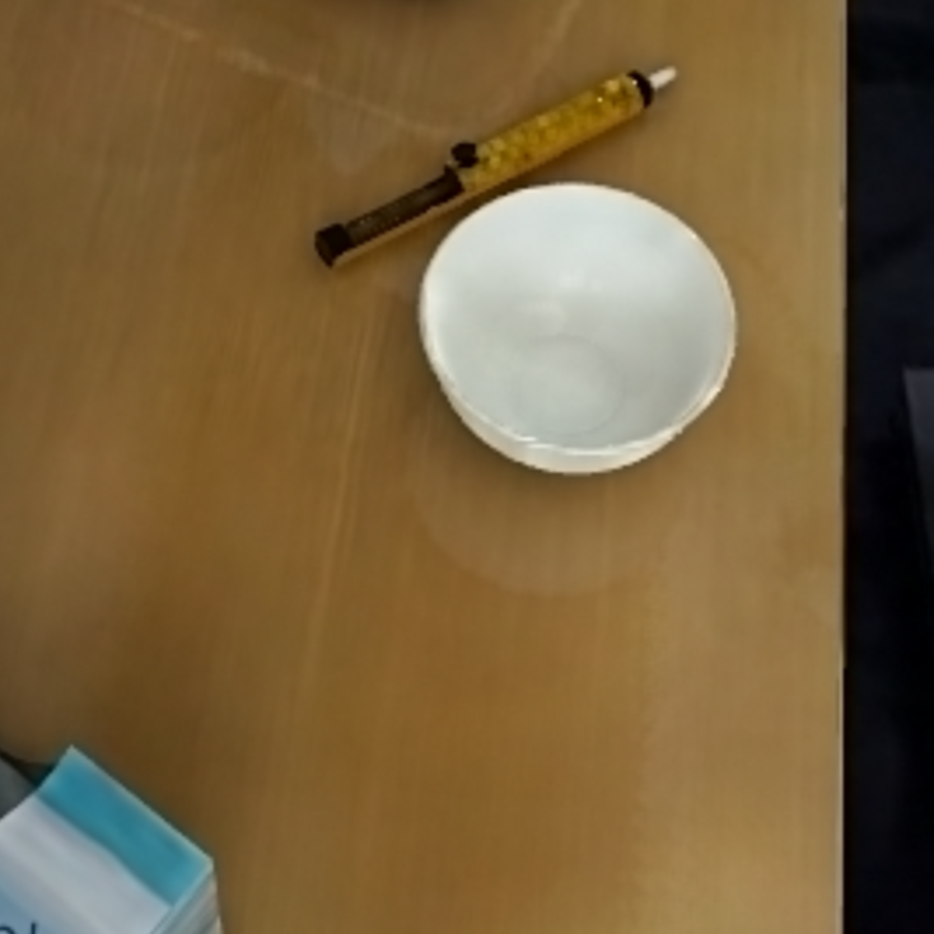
Edge to edge, how wide is the white bowl at column 592, row 355?
A) 18.2 in
B) 2.6 in
C) 5.0 in
D) 9.5 in
C

Need depth of the blue tissue box at column 29, row 918 from the camera.
A) 24.8 in
B) 15.0 in
A

I'm wondering how far the yellow cylinder at column 460, row 176 is from the blue tissue box at column 29, row 918.
A) 21.6 in
B) 15.1 in
B

